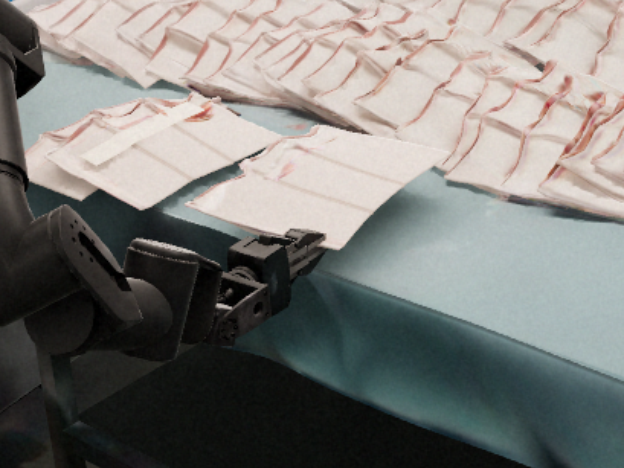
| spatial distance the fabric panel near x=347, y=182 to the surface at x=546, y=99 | 0.4 m |
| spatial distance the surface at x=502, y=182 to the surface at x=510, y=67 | 0.3 m |
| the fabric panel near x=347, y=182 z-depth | 2.1 m |
